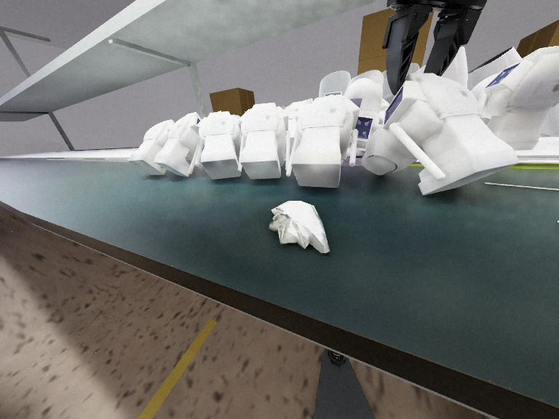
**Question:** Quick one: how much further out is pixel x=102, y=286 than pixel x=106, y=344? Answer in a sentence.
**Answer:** Pixel x=102, y=286 is farther by 0.318 m.

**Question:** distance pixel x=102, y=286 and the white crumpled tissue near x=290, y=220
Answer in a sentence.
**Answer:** It's about 1.583 m.

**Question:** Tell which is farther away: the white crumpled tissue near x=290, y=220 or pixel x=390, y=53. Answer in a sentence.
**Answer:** I think pixel x=390, y=53.

